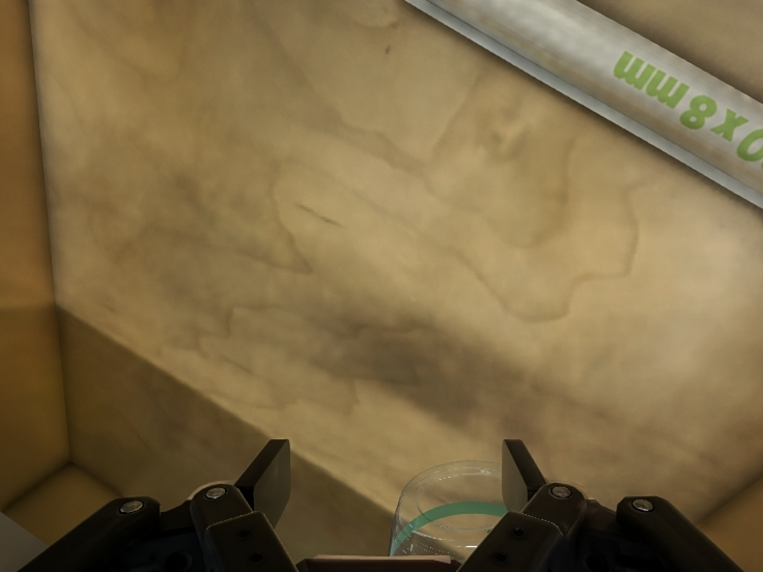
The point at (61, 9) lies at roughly 175 mm from the camera.
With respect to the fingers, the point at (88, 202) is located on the left.
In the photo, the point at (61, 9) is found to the left of the gripper.
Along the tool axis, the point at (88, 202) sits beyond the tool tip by 52 mm.
